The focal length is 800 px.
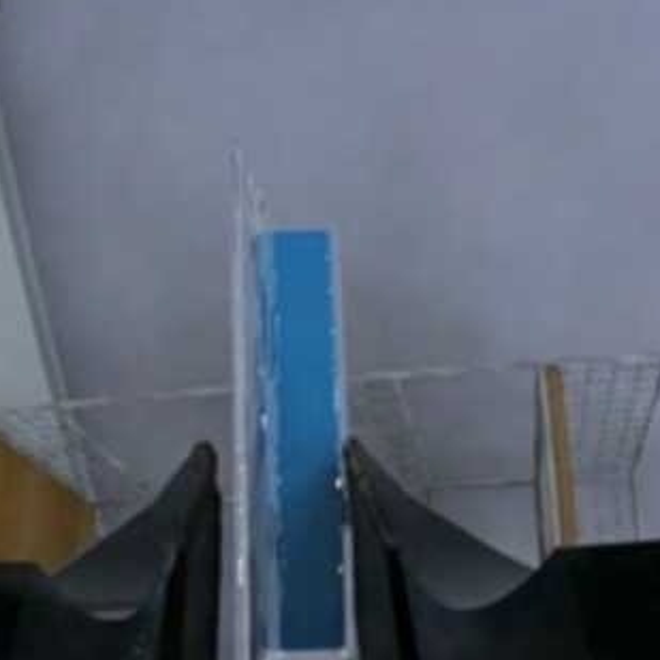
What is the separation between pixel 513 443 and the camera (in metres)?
0.655

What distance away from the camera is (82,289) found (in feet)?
2.270

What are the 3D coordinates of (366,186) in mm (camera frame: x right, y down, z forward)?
(29, -114, 626)

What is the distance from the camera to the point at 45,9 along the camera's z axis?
24.89 inches

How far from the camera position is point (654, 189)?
58.4 centimetres

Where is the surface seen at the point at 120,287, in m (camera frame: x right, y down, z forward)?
(-0.183, -0.040, 0.685)

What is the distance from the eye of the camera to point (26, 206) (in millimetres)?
681

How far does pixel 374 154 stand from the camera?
2.030ft

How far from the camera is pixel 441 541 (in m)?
0.092

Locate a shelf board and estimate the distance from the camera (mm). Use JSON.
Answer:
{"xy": [564, 492], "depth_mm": 414}

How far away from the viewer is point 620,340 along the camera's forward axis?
0.617 metres
